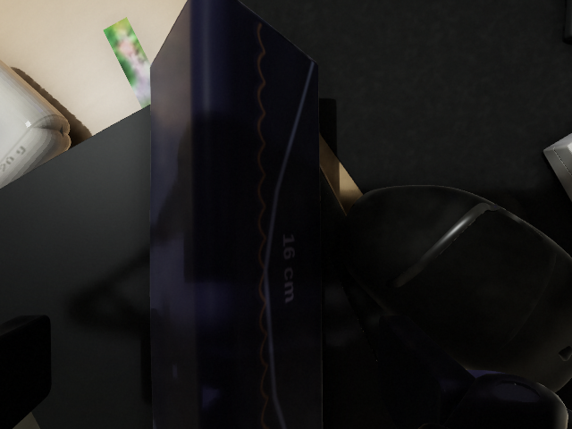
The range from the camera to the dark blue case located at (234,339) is 10.1 cm.
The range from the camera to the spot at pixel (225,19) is 9.7 cm.
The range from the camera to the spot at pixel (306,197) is 13.8 cm.
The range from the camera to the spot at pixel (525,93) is 18.0 cm.
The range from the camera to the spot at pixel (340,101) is 17.8 cm.
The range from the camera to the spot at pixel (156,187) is 13.6 cm.
